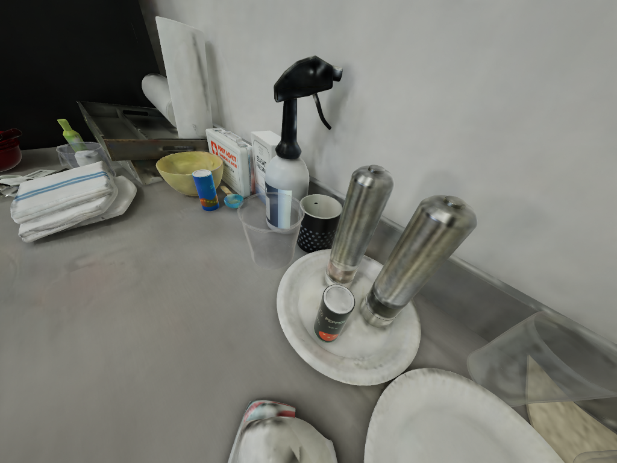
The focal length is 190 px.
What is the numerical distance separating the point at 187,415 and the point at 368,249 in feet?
1.20

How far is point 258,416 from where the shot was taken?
0.20 metres

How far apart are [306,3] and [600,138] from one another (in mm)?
423

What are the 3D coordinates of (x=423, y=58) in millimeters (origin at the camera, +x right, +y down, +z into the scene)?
(146, -219, 242)

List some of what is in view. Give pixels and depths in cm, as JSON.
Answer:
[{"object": "folded towel", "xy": [41, 230], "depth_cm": 34.3}, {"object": "small black shaker", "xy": [337, 314], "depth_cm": 21.9}, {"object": "paper towel roll", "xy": [184, 40], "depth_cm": 47.9}, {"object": "steel grinder", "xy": [383, 300], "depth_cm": 25.9}, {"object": "clear plastic container", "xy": [263, 232], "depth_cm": 28.4}]

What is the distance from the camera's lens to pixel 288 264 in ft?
1.24

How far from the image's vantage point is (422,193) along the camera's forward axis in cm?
30.7

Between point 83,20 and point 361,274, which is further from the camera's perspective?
point 83,20

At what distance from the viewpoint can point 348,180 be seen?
1.305 feet

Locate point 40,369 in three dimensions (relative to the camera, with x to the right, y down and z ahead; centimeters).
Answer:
(-31.4, 16.2, 22.4)

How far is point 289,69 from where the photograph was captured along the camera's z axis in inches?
10.89

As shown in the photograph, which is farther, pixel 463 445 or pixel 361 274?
pixel 361 274

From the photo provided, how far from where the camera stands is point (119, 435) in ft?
0.63

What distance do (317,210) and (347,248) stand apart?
17.5 cm

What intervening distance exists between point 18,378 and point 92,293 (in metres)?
0.11

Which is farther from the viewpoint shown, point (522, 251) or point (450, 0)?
point (522, 251)

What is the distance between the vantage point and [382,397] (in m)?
0.22

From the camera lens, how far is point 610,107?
0.17 meters
